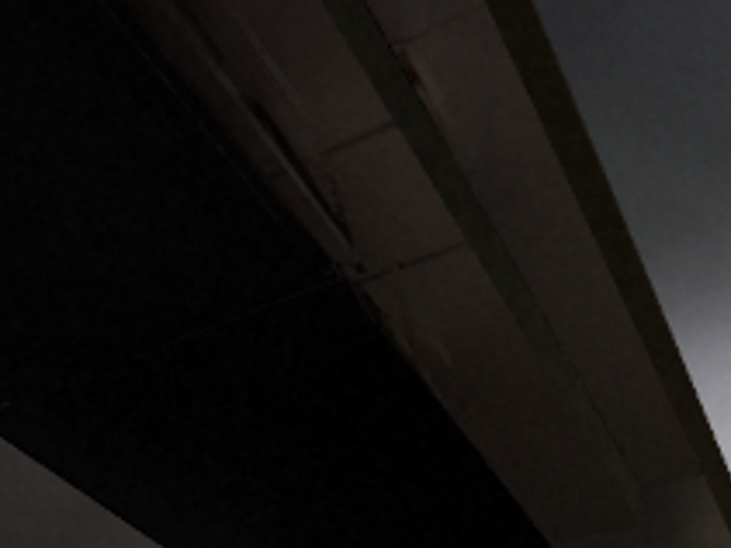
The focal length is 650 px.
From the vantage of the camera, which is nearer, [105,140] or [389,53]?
[389,53]

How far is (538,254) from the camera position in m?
0.794

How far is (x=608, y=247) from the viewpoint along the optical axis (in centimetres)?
56.1

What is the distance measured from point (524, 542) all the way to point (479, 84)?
31.62 inches

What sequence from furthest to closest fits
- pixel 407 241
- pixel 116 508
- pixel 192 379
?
pixel 116 508 → pixel 192 379 → pixel 407 241

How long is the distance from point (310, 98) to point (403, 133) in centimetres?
9.6

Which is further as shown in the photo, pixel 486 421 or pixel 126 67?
pixel 486 421

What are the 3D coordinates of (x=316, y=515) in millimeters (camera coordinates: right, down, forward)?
(-63, 404, 1169)

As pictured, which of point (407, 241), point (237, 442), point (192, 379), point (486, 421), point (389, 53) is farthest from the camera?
point (237, 442)

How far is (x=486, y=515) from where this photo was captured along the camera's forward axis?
1.067 meters

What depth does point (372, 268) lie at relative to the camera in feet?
2.582

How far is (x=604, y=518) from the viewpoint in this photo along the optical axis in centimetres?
102.0

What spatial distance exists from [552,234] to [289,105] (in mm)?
333

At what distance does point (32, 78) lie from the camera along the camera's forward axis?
72.5 cm

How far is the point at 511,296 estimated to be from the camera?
0.769 m

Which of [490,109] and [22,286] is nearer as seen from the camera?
[490,109]

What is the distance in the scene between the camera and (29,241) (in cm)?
88.0

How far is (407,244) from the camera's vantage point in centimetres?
75.0

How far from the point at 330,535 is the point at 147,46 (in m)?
0.868

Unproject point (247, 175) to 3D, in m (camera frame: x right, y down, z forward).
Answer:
(-0.111, -0.104, 0.734)

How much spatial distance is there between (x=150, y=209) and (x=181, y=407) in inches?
13.93

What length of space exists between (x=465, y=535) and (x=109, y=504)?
60.5 cm

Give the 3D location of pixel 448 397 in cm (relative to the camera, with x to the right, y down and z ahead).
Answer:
(12.2, 17.1, 90.7)
